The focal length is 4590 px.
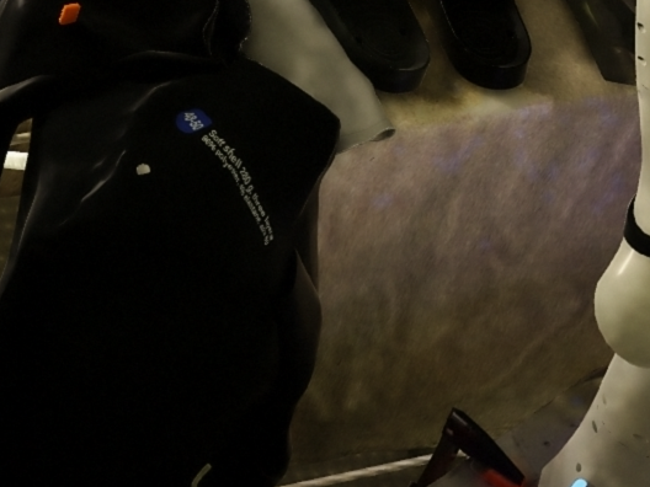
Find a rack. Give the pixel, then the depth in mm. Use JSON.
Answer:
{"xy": [362, 471], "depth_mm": 5222}

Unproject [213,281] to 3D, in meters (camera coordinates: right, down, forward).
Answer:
(-0.104, 0.035, 4.282)

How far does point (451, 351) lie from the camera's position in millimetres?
4719

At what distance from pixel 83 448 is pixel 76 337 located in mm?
127

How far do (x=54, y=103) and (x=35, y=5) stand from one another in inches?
4.07

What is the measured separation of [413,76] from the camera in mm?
4388

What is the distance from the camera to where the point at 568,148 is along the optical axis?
451.5 cm

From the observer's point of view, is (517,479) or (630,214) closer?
(630,214)

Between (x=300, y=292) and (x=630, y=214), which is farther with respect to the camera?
(x=300, y=292)

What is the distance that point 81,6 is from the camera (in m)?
4.331

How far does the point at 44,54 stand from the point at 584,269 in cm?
69.8

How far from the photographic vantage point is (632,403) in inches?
161.44

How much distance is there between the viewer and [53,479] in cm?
438.0

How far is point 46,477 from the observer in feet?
14.364

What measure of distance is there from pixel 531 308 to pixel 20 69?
68.9cm

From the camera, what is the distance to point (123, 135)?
425.3 centimetres

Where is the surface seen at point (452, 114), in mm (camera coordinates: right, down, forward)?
(122, -123, 4408)

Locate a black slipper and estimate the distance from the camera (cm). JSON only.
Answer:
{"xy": [465, 4], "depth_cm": 448.6}
